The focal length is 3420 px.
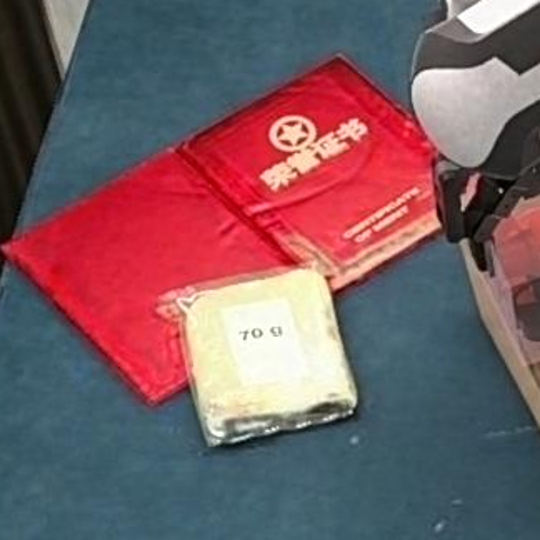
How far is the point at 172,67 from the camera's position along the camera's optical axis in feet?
9.030

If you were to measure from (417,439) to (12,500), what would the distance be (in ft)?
0.965

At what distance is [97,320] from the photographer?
2.558 meters

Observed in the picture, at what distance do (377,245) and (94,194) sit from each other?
0.240 meters

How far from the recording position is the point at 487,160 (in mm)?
1980

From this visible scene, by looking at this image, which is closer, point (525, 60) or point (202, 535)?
point (525, 60)

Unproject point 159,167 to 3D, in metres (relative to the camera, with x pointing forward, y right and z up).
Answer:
(2.663, -0.086, 0.080)

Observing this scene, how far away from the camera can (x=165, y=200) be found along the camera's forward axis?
263.5 cm

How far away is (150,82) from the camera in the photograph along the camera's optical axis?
2744mm

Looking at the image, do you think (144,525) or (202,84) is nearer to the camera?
(144,525)

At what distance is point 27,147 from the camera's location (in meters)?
3.274

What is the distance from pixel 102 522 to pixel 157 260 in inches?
9.89

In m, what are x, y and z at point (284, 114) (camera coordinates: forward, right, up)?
(2.681, 0.011, 0.122)

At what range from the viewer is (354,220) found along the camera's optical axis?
8.477 feet

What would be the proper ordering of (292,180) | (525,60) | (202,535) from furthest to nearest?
(292,180) > (202,535) > (525,60)

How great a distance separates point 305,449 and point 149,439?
118 mm

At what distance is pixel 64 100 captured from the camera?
108.16 inches

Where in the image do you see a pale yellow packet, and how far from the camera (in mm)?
[245, 354], 2468 mm
